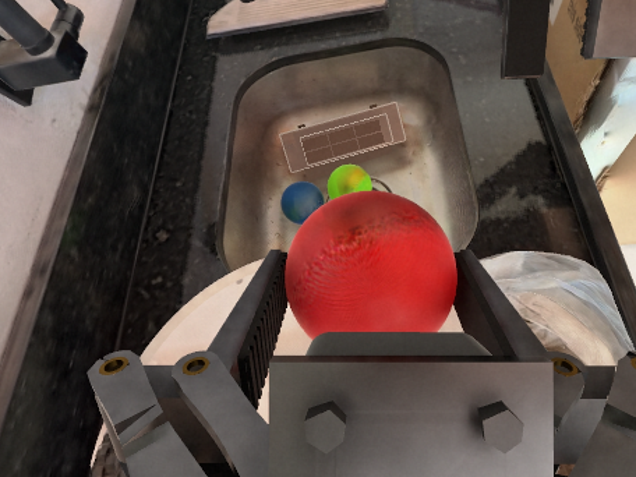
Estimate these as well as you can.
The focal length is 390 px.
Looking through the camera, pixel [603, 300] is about 0.312 m away.
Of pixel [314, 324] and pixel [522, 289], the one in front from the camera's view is pixel [314, 324].
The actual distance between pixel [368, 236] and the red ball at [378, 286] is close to 0.017 m.
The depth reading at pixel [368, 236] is 0.129 m.
